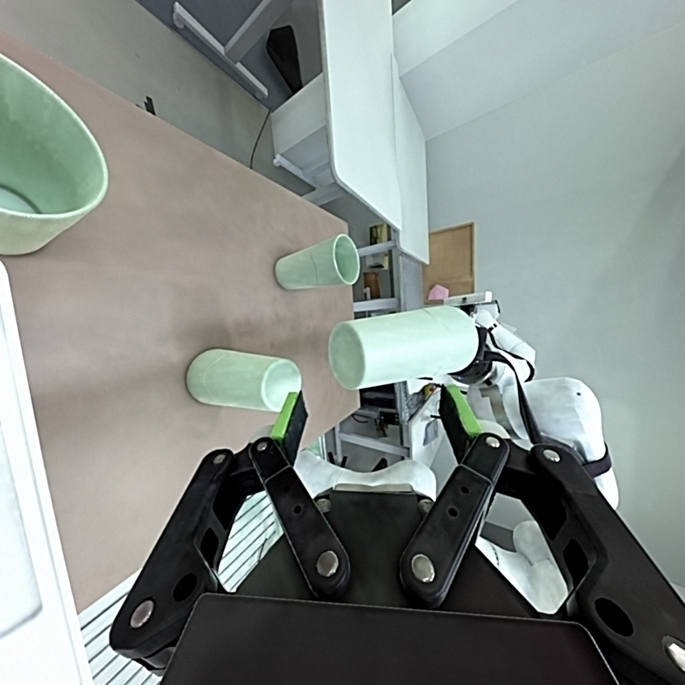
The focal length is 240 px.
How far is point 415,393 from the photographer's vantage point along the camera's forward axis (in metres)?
1.82

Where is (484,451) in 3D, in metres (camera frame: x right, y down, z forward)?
(0.056, 0.043, 0.094)

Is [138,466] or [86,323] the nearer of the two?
[86,323]

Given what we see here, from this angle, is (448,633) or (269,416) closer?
(448,633)

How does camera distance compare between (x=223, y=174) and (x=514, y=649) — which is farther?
(x=223, y=174)

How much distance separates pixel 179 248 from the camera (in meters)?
0.35

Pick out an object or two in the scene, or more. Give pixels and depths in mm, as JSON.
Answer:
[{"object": "green cup", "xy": [454, 335], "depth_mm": 257}]

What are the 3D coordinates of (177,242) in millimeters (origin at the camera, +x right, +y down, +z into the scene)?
(-241, -146, 344)

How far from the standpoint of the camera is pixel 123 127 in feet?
0.97

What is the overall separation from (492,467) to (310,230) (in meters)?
0.61

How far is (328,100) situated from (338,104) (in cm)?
4.7

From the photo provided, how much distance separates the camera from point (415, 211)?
1.39 metres

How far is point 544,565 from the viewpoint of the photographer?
19.12 inches

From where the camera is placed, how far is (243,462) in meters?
0.11

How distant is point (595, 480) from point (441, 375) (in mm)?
1201

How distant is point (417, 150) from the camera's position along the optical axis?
1428mm

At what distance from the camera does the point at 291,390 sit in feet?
1.03

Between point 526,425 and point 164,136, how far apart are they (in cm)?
68.4
